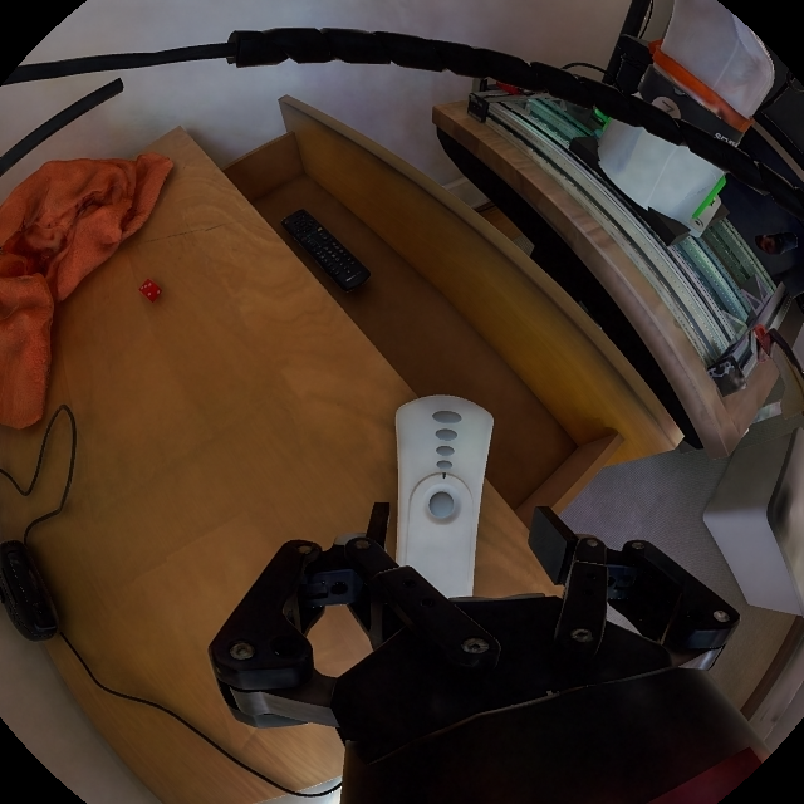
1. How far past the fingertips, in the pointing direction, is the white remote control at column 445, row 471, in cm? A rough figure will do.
Roughly 3 cm.
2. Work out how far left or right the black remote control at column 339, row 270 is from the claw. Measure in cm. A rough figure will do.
From here, 12 cm to the left.
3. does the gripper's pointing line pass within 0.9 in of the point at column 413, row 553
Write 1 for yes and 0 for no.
0
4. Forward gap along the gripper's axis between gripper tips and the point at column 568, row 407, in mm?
Roughly 259 mm.
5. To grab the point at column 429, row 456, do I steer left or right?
Left, I think.
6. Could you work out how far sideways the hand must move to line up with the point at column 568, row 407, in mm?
About 182 mm to the right, I think.
